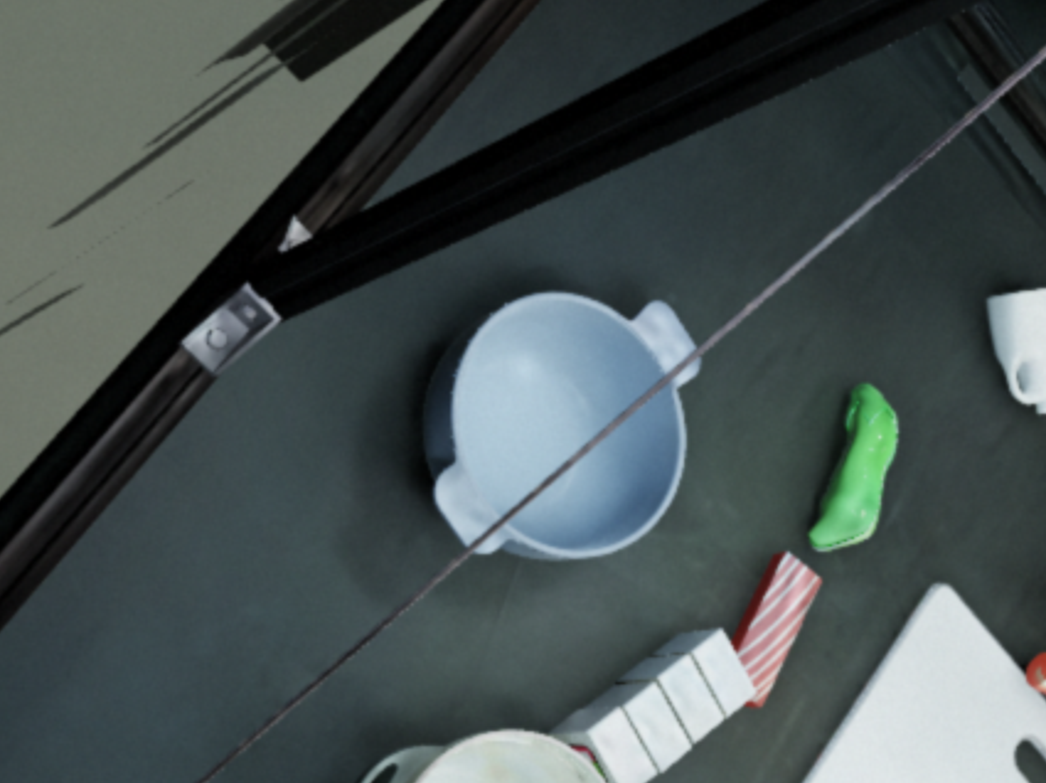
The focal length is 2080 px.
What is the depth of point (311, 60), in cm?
171.1
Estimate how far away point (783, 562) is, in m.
1.036
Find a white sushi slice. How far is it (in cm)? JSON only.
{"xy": [682, 683], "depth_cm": 96.1}
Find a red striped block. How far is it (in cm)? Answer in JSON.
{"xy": [766, 631], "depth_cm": 102.5}
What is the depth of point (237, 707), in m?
0.869
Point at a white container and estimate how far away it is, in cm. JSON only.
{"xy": [1010, 316], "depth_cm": 113.1}
